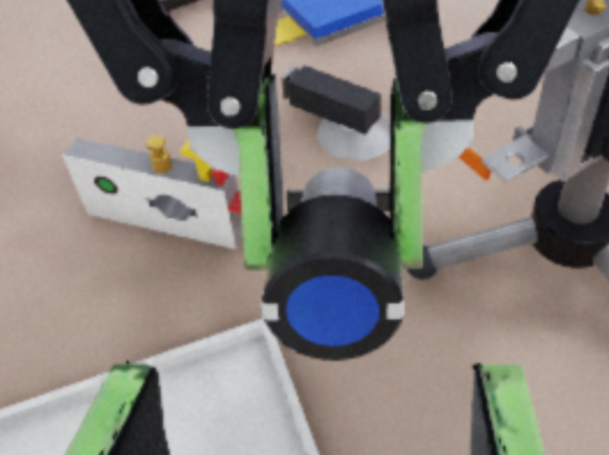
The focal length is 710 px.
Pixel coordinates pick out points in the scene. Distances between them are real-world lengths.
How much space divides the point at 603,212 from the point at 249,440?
0.224 m

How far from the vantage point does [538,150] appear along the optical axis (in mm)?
313

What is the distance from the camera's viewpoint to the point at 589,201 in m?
0.366

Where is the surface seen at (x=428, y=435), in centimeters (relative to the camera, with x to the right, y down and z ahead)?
(6.3, 10.4, 36.5)

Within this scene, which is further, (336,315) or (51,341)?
(51,341)

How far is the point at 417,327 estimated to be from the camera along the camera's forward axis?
0.405 meters

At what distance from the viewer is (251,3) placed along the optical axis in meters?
0.152

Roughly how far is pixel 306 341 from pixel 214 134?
55 millimetres

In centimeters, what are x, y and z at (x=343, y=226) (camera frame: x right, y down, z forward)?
(1.0, 0.0, 17.0)

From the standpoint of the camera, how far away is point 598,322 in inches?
15.65

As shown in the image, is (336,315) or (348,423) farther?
(348,423)

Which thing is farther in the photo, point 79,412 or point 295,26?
point 295,26

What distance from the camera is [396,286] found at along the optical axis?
16.6cm

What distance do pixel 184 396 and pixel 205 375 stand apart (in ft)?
0.048

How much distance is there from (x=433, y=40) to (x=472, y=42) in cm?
1.9

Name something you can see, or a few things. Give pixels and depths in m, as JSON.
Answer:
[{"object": "grey rectangular plate", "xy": [109, 194], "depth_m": 0.448}, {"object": "lens", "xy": [343, 274], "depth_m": 0.164}, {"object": "flash gun", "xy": [350, 106], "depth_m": 0.477}]

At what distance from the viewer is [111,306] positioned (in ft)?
1.407

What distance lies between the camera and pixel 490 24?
0.175m
